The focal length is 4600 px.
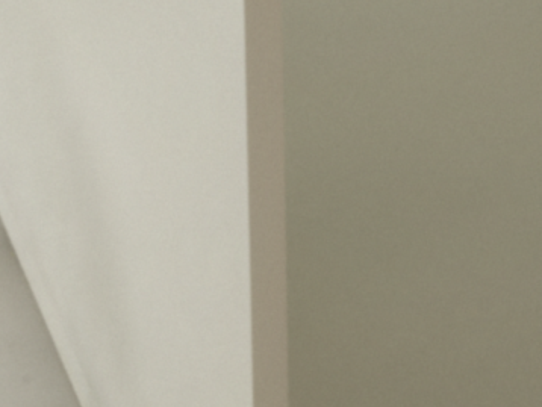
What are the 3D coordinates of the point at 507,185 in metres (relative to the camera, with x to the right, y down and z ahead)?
(0.146, -0.011, 2.847)

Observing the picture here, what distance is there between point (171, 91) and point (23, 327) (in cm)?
50.1

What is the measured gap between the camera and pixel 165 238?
7.676 feet

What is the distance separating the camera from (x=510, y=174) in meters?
2.85

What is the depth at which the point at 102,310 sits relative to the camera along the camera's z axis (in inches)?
100.30

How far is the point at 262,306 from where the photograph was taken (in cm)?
218.5

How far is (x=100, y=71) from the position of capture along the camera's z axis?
2.41 meters

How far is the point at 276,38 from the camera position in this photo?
2.08 metres

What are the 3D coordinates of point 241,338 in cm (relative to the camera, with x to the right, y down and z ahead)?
(-1.4, 6.5, 221.7)

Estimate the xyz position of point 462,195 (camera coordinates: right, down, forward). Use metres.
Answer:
(0.118, -0.005, 2.840)

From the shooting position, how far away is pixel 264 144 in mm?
2121

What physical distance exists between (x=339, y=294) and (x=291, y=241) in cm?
5.7

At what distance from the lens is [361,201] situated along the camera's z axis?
111.67 inches

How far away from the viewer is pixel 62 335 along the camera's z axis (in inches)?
105.58
